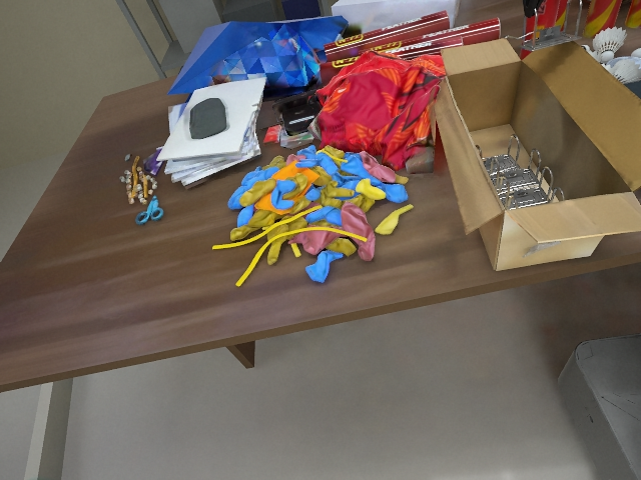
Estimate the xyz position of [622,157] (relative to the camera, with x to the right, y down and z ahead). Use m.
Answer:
(0.394, -0.108, 0.499)

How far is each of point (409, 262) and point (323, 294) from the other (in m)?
0.156

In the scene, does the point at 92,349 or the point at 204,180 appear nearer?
the point at 92,349

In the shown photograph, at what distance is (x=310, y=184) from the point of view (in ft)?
2.572

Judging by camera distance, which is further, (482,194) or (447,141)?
(447,141)

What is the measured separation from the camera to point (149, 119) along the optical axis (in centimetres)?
127.4

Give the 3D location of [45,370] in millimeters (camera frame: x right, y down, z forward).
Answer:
(-494, 235, 686)

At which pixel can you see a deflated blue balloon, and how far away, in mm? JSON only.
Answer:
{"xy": [335, 214], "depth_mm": 724}

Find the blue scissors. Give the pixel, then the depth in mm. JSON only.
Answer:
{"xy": [153, 203], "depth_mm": 930}

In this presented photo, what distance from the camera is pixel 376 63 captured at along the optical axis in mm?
879

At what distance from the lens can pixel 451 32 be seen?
3.366ft

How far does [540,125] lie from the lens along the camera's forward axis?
68.0 centimetres

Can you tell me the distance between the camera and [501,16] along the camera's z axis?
1146 millimetres

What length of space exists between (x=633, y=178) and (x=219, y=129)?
0.821 metres

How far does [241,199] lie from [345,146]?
0.261 meters

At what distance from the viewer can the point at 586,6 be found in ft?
3.488

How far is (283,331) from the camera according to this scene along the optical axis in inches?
25.29

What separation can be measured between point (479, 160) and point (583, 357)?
68.4cm

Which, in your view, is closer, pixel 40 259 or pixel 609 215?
pixel 609 215

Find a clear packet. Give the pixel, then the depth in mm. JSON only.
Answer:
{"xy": [305, 140], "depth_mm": 958}

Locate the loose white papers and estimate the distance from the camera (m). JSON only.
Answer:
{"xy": [224, 147], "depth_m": 0.905}
